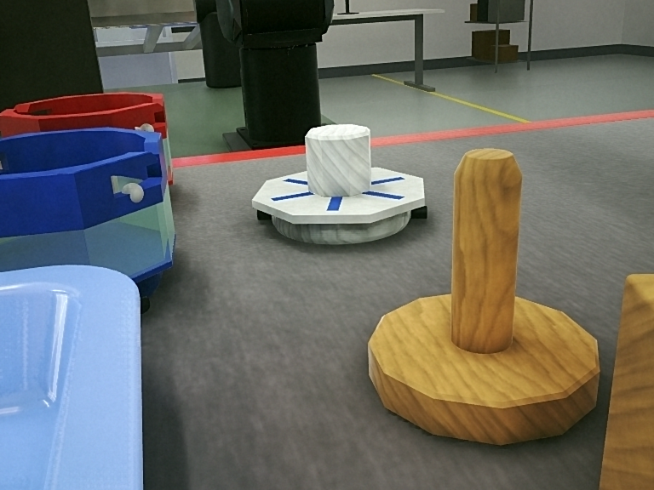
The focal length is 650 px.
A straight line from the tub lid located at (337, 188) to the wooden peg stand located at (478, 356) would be 14 centimeters long.
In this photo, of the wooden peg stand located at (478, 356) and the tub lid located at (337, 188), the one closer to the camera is the wooden peg stand.
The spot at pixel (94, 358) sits 13 centimeters from the camera.
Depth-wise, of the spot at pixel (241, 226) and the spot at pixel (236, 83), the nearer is the spot at pixel (241, 226).
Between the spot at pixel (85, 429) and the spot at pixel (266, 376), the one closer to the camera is the spot at pixel (85, 429).
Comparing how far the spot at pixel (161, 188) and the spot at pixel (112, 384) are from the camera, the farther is the spot at pixel (161, 188).
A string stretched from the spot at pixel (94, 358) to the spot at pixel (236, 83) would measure 98 centimeters.
